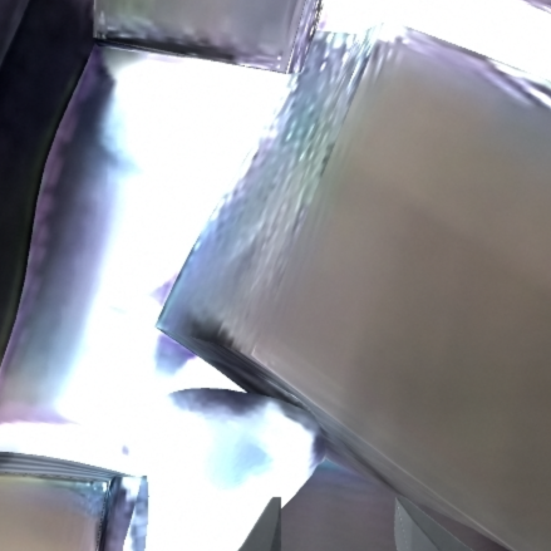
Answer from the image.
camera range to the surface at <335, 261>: 16.4 centimeters.
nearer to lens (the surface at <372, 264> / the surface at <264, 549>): The surface at <264, 549>.
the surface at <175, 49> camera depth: 18.0 centimeters.
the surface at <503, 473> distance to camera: 15.8 centimeters.
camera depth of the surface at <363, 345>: 16.3 centimeters.
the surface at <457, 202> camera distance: 16.1 centimeters.
